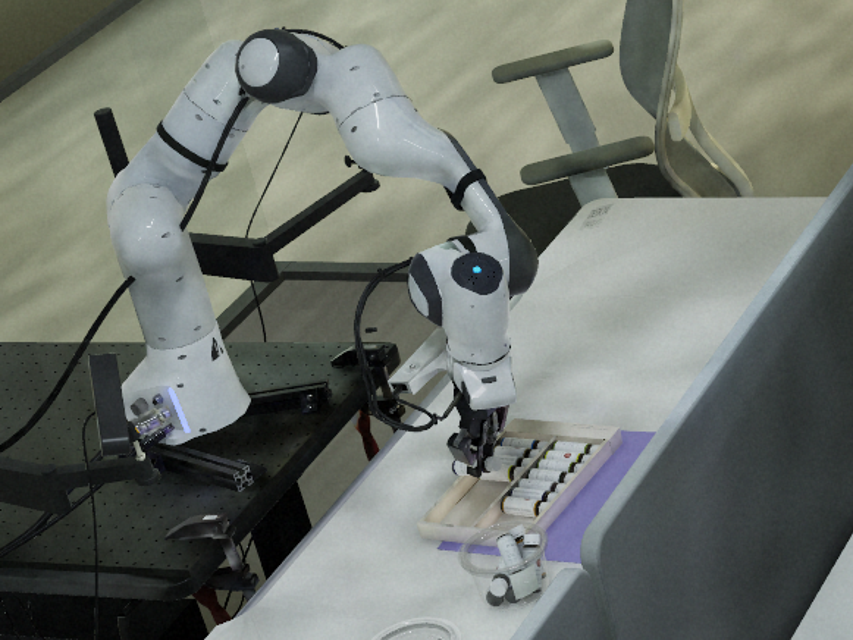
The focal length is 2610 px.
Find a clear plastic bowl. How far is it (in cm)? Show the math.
Location: (474, 560)
Opposite edges: (471, 577), (544, 553)
Apparent size = √((544 − 471)² + (577 − 553)²) = 77 px
Actual size ≈ 10.4 cm
Distance from the camera = focal length × actual size ÷ apparent size = 2610 × 10.4 ÷ 77 = 352.5 cm
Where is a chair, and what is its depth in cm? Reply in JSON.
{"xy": [698, 179], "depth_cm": 509.9}
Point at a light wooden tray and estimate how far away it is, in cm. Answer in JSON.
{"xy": [447, 520], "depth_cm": 371.4}
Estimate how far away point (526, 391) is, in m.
4.00
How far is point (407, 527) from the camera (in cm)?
372.7
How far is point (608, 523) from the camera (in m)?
2.83
